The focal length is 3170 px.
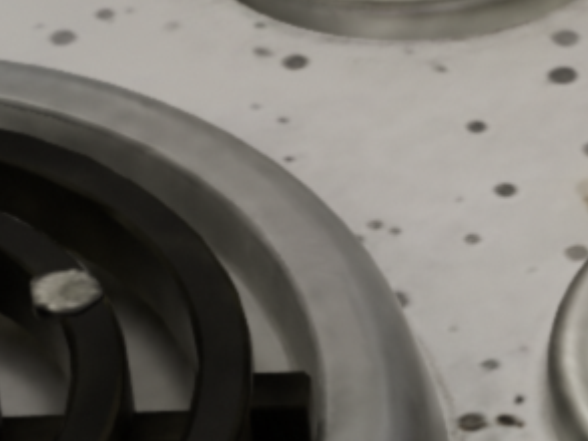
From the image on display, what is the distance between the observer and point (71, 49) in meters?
0.36

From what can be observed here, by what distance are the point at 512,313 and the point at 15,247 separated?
0.165 feet

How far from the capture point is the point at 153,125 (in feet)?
1.06

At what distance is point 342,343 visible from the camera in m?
0.29

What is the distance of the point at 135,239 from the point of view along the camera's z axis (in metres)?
0.30

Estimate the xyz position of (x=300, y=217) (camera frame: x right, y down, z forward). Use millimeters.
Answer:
(1, 0, 310)

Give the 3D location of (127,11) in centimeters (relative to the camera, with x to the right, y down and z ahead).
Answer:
(-1.9, -2.4, 36.3)

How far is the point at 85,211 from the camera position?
0.31 m

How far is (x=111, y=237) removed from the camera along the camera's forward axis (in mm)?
306

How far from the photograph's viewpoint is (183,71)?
35.3cm

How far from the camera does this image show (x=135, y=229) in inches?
11.90

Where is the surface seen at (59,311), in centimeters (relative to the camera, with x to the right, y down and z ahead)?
(-2.2, 0.8, 29.3)

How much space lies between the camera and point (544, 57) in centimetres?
34.9

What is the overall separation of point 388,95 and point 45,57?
40mm
